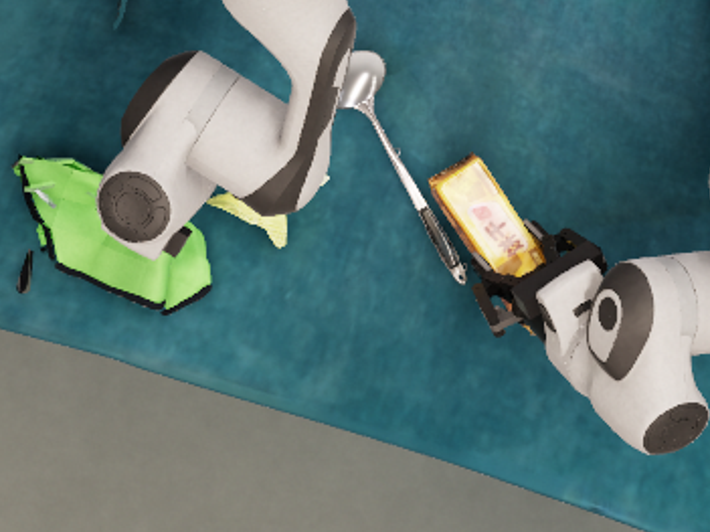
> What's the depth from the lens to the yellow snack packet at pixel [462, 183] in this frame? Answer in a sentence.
In camera coordinates, the yellow snack packet at pixel [462, 183] has a depth of 2.96 m.
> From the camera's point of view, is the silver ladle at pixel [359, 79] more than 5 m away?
No.
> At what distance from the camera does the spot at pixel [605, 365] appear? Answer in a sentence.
The distance between the lens and the spot at pixel [605, 365] is 2.72 m.
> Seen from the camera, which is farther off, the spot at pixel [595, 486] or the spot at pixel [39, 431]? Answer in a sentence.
Measured from the camera, the farther of the spot at pixel [595, 486] and the spot at pixel [39, 431] is the spot at pixel [39, 431].
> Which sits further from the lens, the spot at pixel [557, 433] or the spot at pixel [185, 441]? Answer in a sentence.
Between the spot at pixel [557, 433] and the spot at pixel [185, 441], the one that lies farther from the camera is the spot at pixel [185, 441].
